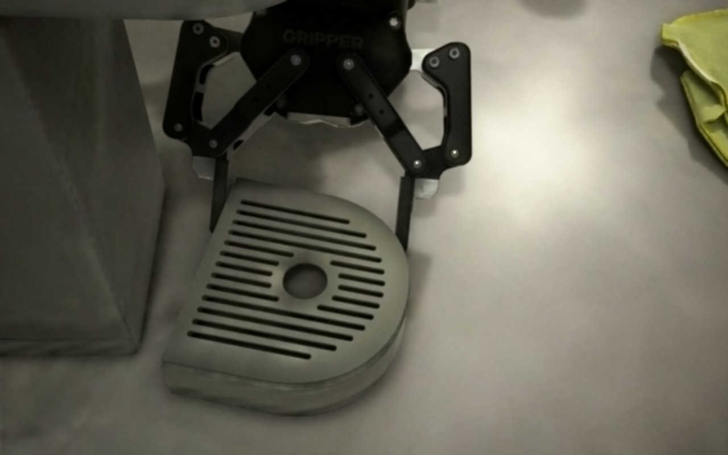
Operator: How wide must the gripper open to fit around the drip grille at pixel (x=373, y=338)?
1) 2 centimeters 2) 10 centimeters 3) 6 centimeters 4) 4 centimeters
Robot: 2) 10 centimeters
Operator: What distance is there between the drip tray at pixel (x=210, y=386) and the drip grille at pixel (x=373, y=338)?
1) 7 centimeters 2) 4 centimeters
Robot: 1) 7 centimeters
